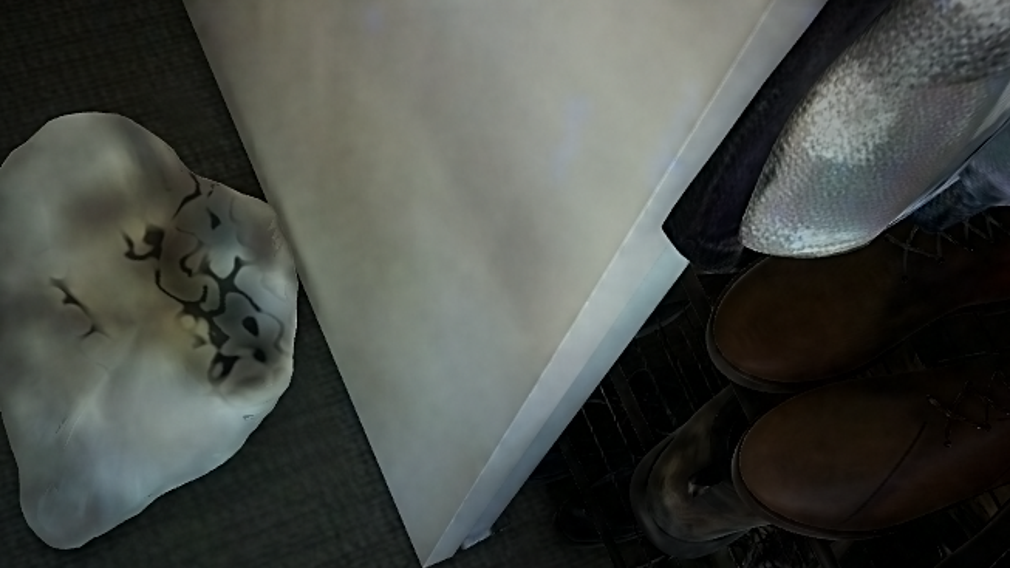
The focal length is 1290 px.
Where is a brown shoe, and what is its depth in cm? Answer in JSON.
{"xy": [857, 446], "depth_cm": 84.5}
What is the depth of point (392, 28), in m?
0.83
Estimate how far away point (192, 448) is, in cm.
126.1
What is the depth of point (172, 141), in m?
1.46
